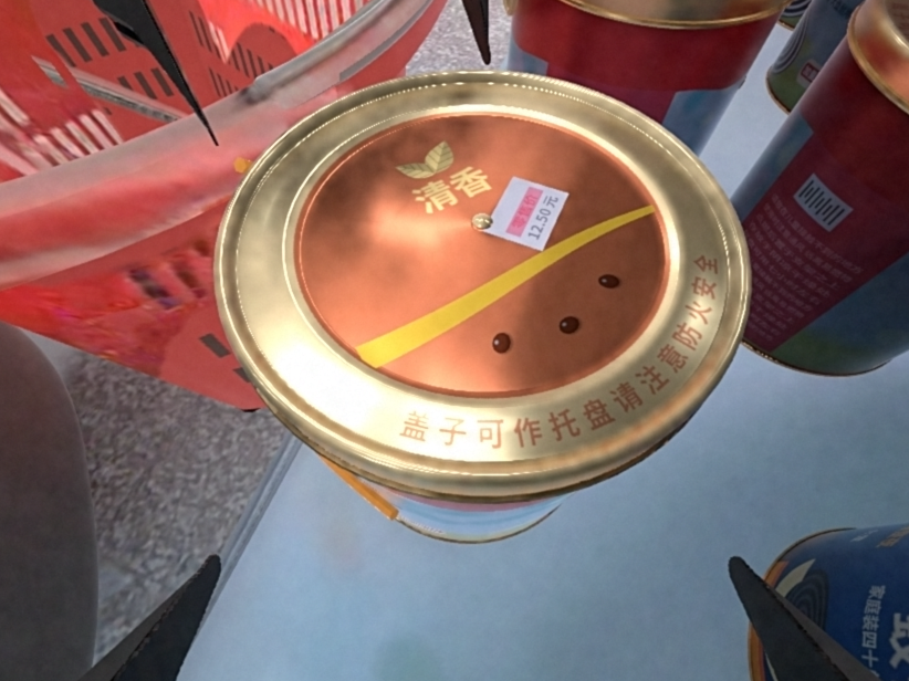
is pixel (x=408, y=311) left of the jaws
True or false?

True.

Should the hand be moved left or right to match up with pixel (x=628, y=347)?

right

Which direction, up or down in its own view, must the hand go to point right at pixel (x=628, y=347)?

up

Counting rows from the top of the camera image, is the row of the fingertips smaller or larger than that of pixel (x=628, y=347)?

Larger.

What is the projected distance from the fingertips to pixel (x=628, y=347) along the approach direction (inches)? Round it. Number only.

1

